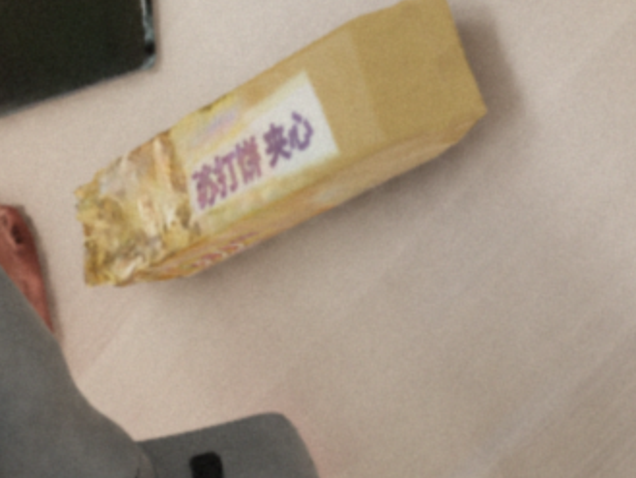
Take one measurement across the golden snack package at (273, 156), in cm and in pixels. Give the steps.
True size: about 7.0 cm
Opposite edges: (238, 85), (305, 220)
Size in pixels = sqrt((305 - 238)^2 + (220 - 85)^2) = 151 px
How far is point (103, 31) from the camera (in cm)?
55.6
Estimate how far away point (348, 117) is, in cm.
42.8
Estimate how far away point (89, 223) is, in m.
0.511
